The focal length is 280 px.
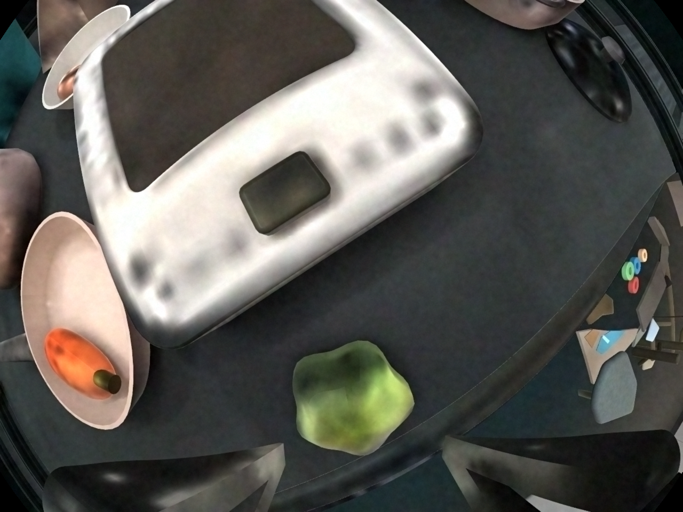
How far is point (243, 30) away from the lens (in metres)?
0.088

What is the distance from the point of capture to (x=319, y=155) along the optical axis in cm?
8.5

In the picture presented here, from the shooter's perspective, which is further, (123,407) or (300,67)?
(123,407)

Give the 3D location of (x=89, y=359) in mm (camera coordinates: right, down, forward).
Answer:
(-140, 58, 102)

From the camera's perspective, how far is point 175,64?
0.287 ft

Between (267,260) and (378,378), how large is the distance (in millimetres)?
61

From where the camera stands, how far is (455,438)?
0.071 meters

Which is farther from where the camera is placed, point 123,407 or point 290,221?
point 123,407

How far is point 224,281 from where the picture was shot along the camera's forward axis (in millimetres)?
83

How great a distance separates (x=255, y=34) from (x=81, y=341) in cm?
18.6

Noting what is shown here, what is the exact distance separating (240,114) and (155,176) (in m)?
0.040

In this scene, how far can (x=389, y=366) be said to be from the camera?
11.5 cm

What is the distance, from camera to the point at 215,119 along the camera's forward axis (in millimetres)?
87

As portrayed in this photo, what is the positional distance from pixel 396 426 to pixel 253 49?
0.536ft

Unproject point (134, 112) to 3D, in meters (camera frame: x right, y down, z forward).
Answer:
(-0.090, -0.063, 0.087)

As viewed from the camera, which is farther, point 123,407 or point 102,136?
point 123,407

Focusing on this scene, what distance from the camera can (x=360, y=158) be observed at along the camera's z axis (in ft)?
0.278
